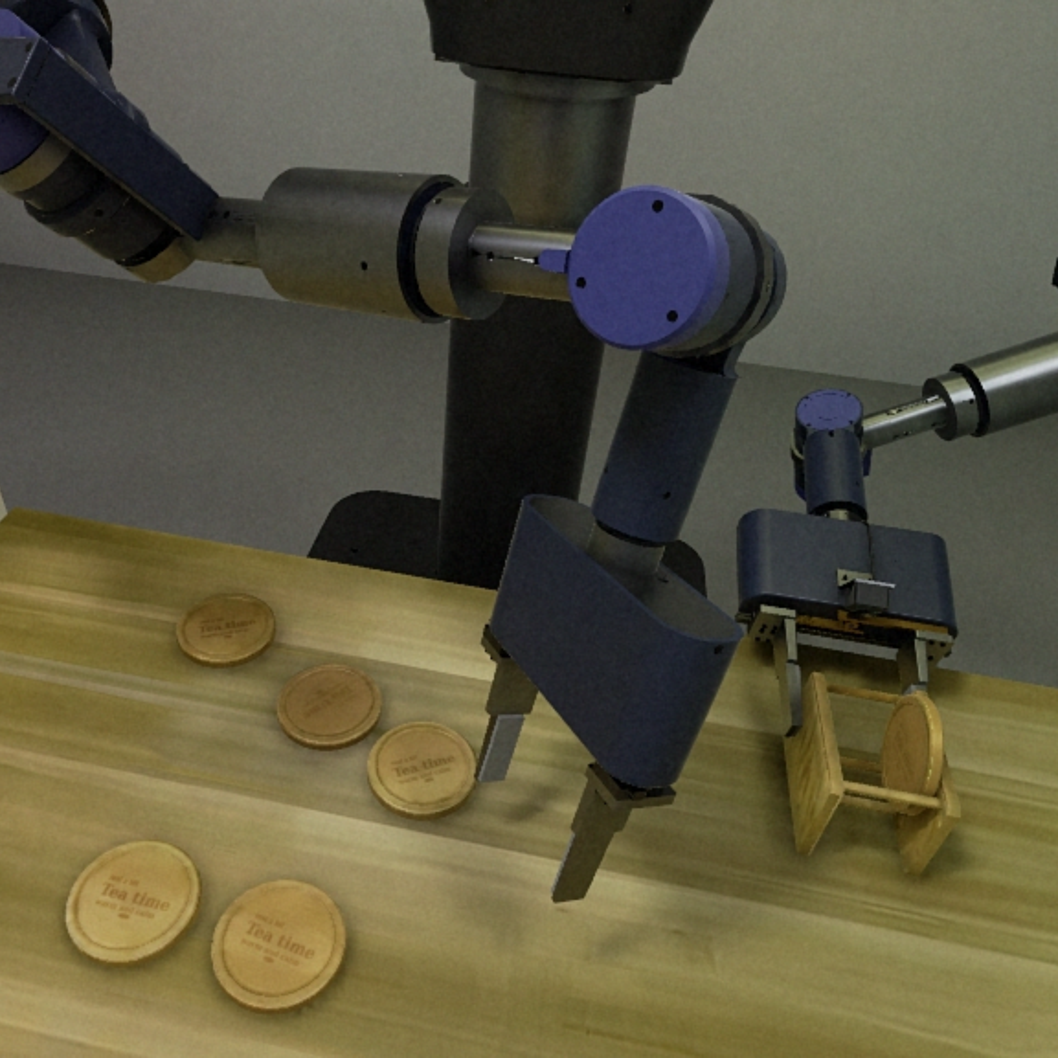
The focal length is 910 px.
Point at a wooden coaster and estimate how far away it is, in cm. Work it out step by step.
Position in the image: (265, 965)
Opposite edges: (211, 945), (347, 945)
Apparent size = 347 − 211 = 136 px
Actual size ≈ 7.6 cm
Depth = focal length × actual size ÷ apparent size = 910 × 7.6 ÷ 136 = 50.9 cm
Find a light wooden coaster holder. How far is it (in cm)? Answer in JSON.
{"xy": [922, 829], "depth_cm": 56.9}
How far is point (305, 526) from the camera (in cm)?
199.8
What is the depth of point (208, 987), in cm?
50.4
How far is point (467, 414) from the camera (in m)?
0.916
